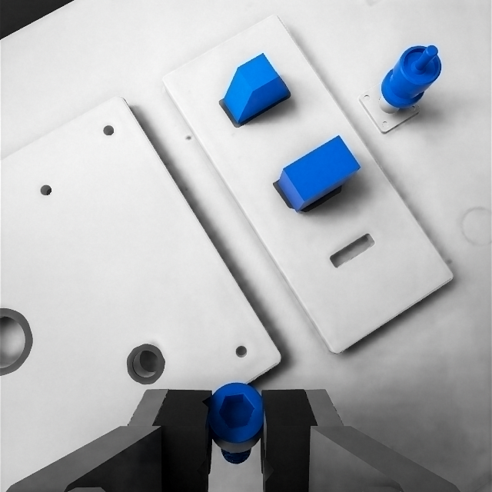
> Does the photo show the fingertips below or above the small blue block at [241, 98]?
below
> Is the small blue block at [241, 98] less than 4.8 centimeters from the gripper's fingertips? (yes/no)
no
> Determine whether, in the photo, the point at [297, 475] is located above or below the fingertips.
below
